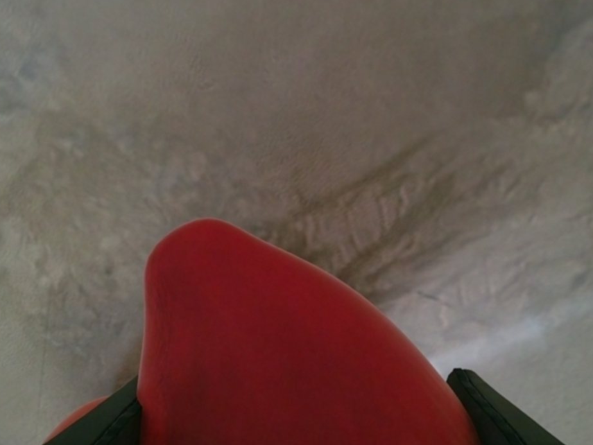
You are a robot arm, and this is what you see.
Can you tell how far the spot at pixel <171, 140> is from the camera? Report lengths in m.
Approx. 0.119 m
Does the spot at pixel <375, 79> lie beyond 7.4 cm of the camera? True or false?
True
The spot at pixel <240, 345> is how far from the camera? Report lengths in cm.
Approx. 6.6 cm
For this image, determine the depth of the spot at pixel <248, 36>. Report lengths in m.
Approx. 0.108 m
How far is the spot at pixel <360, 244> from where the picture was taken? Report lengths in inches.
Approx. 4.7 in
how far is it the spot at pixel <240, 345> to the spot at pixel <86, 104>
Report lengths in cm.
Approx. 8.7 cm
